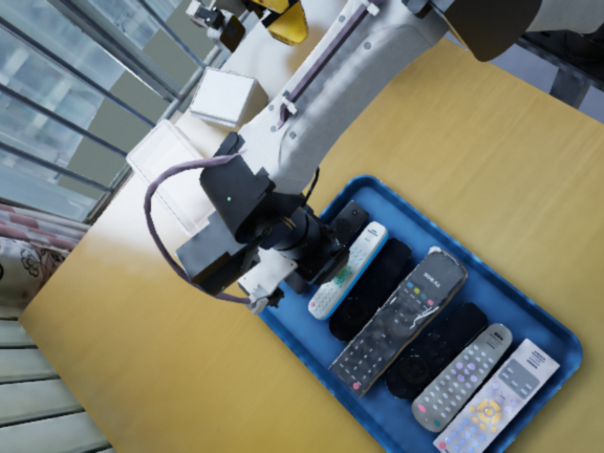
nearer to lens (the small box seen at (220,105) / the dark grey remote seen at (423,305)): the dark grey remote
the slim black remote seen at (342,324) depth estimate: 62.3 cm
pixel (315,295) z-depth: 64.9 cm
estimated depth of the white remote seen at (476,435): 54.0 cm
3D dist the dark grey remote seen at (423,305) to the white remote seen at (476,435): 16.2 cm
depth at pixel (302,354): 63.5 cm
